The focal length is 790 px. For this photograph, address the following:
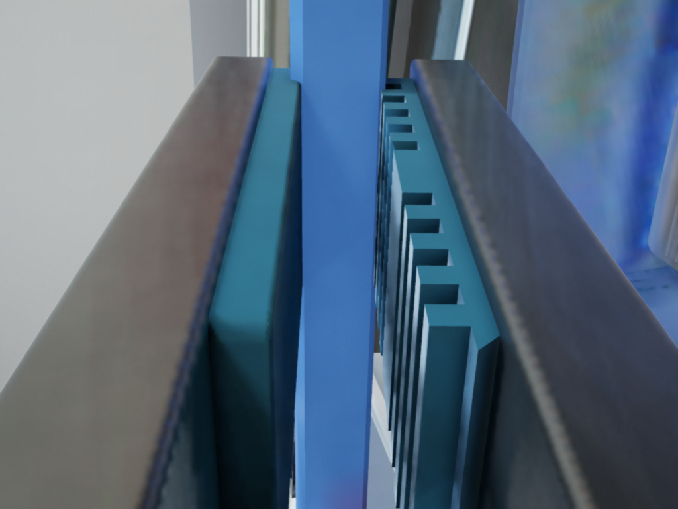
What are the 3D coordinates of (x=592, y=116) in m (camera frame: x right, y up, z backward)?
(0.046, 0.025, -0.144)

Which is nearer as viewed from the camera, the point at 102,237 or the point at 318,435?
the point at 102,237

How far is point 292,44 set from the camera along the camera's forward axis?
0.071 metres

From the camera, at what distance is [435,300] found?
0.041 m

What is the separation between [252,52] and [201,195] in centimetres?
35.7

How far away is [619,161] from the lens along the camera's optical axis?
14.9 cm

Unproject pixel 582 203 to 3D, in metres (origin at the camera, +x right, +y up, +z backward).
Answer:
(0.047, 0.010, -0.152)

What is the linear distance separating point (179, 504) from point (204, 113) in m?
0.038

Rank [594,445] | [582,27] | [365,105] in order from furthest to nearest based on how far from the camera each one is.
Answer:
[582,27] → [365,105] → [594,445]

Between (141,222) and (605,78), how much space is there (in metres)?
0.117

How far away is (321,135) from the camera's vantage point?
0.074 metres

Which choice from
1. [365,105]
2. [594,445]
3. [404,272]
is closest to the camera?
[594,445]

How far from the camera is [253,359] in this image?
37 mm

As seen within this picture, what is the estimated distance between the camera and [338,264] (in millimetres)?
80

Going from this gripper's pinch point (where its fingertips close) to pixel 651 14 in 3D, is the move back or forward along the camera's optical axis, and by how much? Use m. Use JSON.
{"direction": "forward", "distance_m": 0.054}

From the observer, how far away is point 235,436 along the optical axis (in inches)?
1.54

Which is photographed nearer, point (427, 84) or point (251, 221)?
point (251, 221)

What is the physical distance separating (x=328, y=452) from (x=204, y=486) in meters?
0.058

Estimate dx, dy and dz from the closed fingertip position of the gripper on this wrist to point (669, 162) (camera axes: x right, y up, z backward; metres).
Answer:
(0.063, 0.008, -0.067)

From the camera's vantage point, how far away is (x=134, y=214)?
4.5 centimetres

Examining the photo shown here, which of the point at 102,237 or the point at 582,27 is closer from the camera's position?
the point at 102,237

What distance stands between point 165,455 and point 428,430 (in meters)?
0.017

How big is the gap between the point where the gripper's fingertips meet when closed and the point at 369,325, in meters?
0.017

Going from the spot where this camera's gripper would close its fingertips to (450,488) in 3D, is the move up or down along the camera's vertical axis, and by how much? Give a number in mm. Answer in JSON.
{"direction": "down", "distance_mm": 22}

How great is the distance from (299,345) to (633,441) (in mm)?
59

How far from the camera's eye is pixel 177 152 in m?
0.054

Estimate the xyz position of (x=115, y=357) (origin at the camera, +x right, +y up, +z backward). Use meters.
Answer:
(-0.009, -0.004, -0.032)
